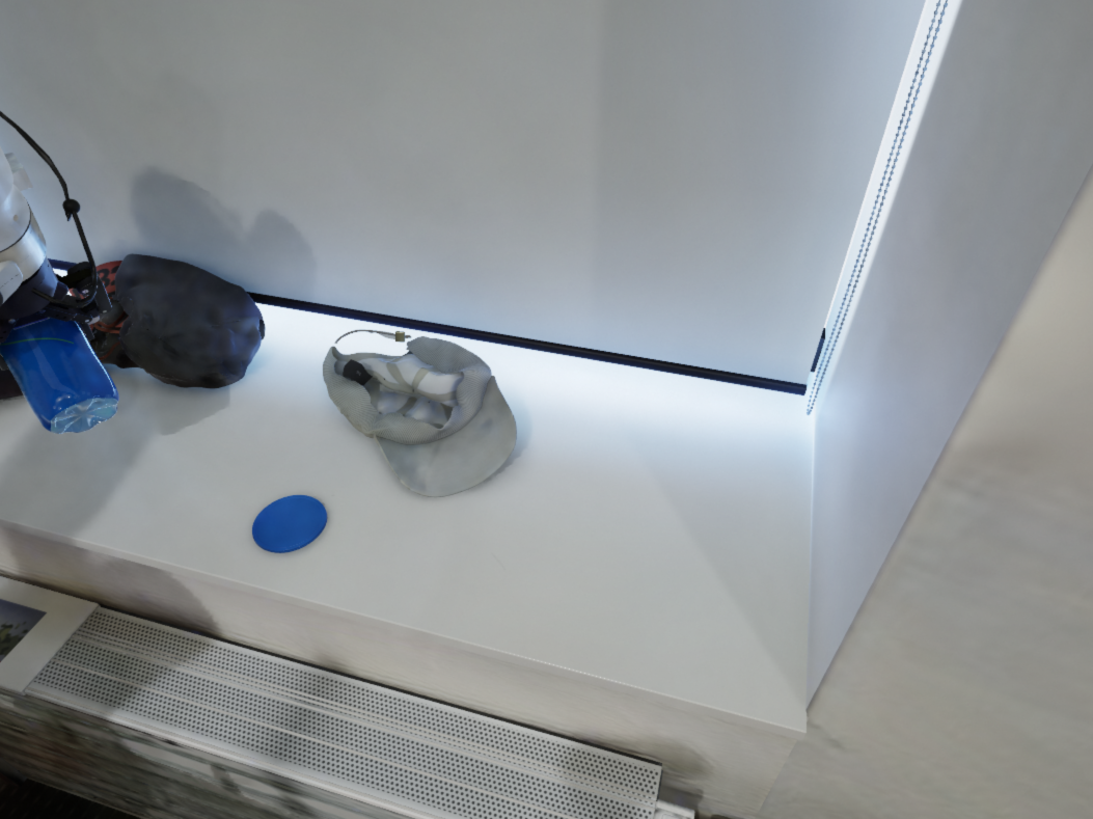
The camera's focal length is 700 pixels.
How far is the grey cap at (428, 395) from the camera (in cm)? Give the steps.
True size ≈ 17.4 cm
Edges: (375, 442), (476, 355)
Size in the image = √((476 − 375)² + (442 − 355)²) = 133 px
Depth = focal length × true size ÷ size in the image = 700 × 17.4 ÷ 133 = 91.6 cm
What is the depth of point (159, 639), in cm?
86.6
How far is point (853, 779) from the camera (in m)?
0.687
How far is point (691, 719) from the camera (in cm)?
69.6
